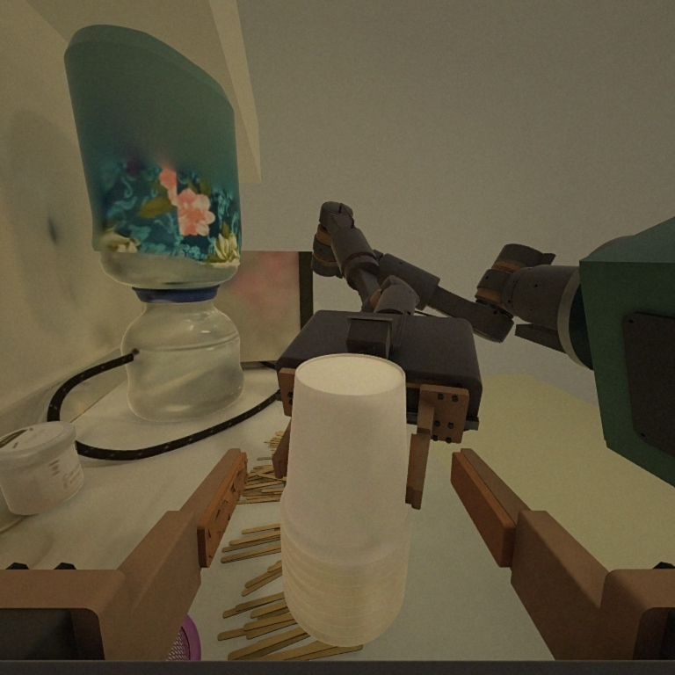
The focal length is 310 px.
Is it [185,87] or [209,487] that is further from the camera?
[185,87]

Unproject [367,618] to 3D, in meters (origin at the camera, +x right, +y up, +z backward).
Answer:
(0.014, -0.130, -0.142)

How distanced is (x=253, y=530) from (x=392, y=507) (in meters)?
0.314

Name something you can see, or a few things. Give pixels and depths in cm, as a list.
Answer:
- teal floral bottle (135,192): 50.4 cm
- clear jar (169,347): 58.5 cm
- black braided hose (89,449): 48.7 cm

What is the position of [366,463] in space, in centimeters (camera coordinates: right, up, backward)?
(1.1, -5.1, -12.4)

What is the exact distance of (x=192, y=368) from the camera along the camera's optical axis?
607mm

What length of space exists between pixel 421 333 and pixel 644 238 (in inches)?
9.82

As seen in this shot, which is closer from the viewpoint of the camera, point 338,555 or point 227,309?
point 338,555

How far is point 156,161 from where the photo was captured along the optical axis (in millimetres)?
499

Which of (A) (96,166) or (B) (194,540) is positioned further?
(A) (96,166)

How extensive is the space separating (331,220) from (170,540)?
58.0cm

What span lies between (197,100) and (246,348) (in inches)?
22.65

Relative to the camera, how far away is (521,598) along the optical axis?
0.073 m

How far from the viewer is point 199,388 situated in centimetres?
62.4

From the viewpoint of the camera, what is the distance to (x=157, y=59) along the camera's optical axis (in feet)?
1.544

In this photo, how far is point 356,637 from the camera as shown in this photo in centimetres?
14.4

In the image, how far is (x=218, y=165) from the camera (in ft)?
1.850

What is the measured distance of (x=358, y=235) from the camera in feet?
1.669
